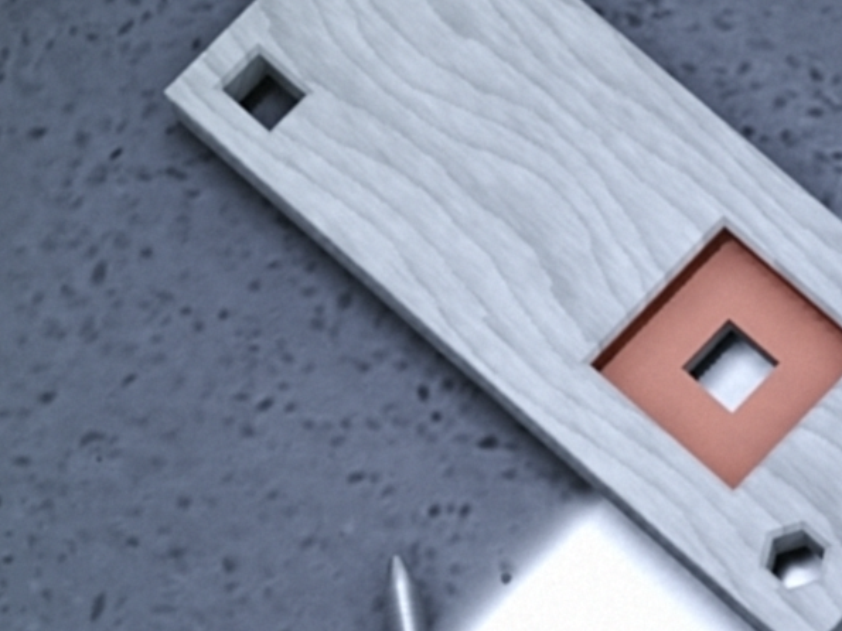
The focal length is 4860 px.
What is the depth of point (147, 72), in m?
0.79
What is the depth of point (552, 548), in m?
0.76
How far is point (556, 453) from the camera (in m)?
0.76
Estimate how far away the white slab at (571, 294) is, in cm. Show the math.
True size ≈ 5.7 cm
Opposite edges: (487, 391), (724, 123)
Size in pixels = √((724 − 487)² + (391 − 123)²) = 358 px
Depth = focal length × true size ÷ size in pixels = 4860 × 5.7 ÷ 358 = 77.4 cm
